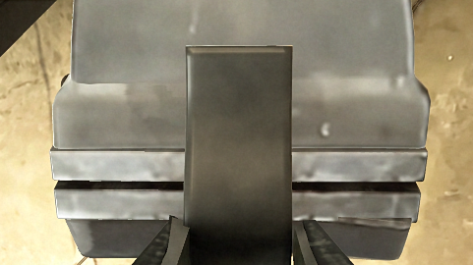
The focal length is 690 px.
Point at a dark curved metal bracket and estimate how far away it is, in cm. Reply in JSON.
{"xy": [254, 142], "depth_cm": 14.2}
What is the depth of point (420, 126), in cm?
21.6
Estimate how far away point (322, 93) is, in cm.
21.6
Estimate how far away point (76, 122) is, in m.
0.221
